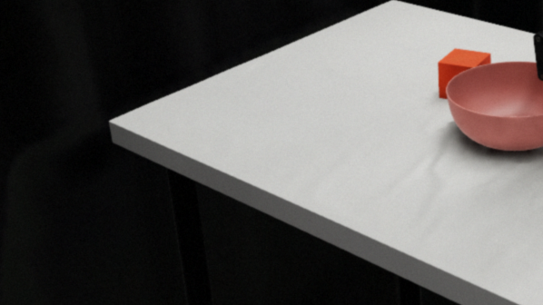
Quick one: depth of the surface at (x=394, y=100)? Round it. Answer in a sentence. Its depth is about 1.6 m.
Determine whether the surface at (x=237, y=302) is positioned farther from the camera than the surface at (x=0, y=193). yes
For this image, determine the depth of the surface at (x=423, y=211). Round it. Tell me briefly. About 1.3 m from the camera.
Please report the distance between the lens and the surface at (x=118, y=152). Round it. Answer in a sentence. It's roughly 1.9 m from the lens.
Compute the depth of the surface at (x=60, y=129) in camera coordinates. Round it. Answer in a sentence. Its depth is about 1.8 m.
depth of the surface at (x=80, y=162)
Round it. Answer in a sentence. The surface at (x=80, y=162) sits about 1.8 m away.
